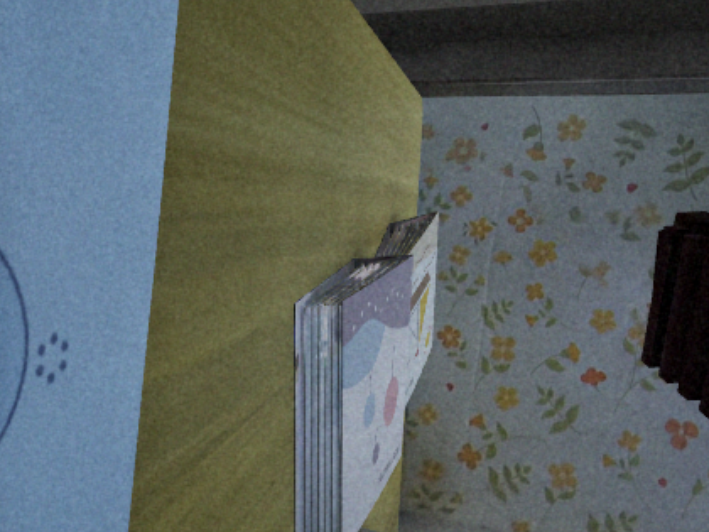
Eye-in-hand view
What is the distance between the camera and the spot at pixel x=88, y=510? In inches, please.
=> 5.0 in
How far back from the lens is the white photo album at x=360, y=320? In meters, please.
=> 0.352 m
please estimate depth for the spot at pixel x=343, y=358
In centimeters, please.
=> 33.6 cm
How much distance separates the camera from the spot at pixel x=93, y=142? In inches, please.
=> 4.6 in
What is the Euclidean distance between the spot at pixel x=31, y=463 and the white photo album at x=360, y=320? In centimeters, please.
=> 25.4 cm
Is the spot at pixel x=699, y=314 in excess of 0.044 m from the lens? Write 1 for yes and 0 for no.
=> 1
